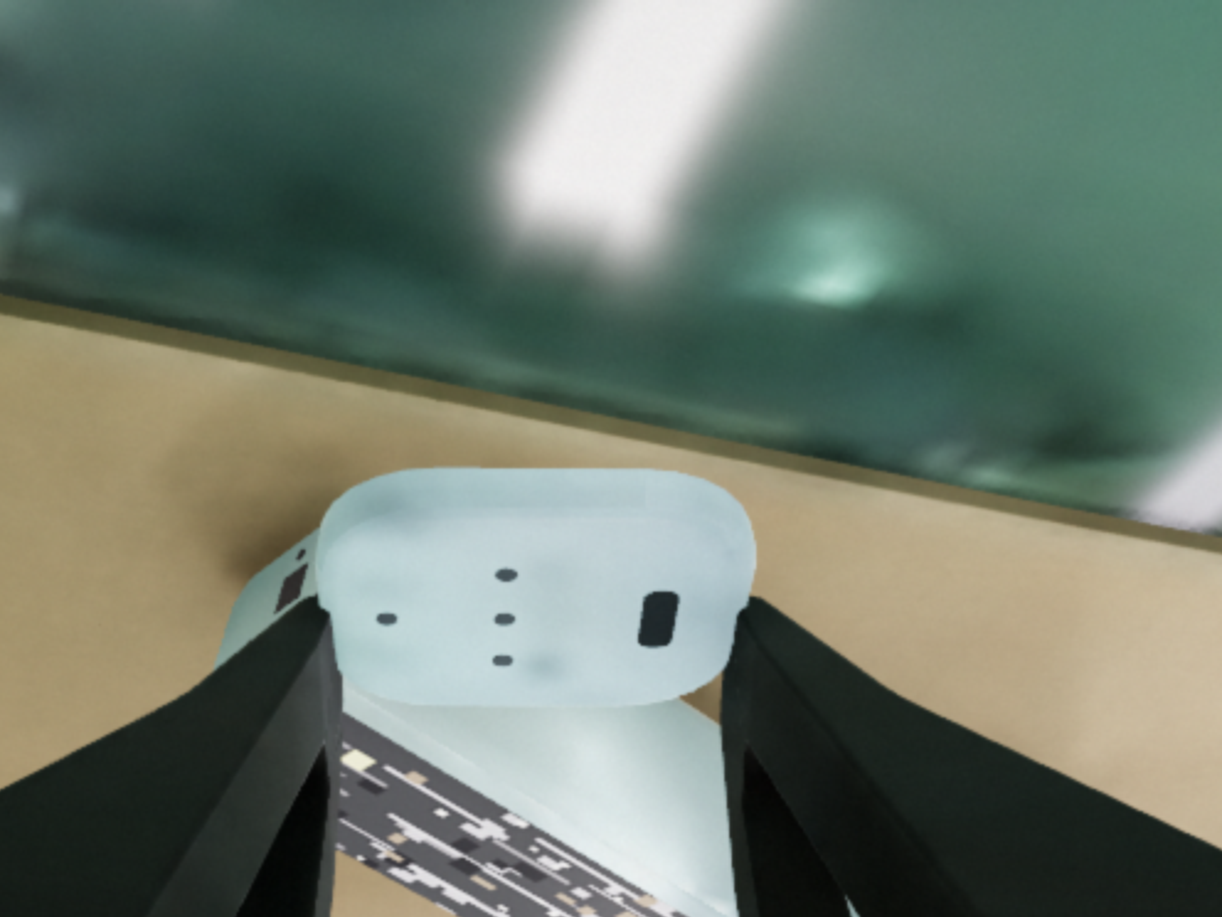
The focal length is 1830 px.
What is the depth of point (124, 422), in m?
0.21
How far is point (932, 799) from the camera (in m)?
0.11
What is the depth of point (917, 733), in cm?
12.0
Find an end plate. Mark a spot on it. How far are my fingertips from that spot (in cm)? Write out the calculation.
Where the fingertips would meet: at (532, 657), depth ≈ 16.6 cm
End plate: at (439, 602), depth ≈ 15.3 cm
Forward = object depth - fingertip depth = 15.3 - 16.6 = -1.3 cm
Right of the fingertips ≈ -0.8 cm
Down from the fingertips ≈ -0.6 cm
Total distance = √(forward² + right² + down²) = √((-1.3)² + (-0.8)² + (-0.6)²) = 1.6 cm
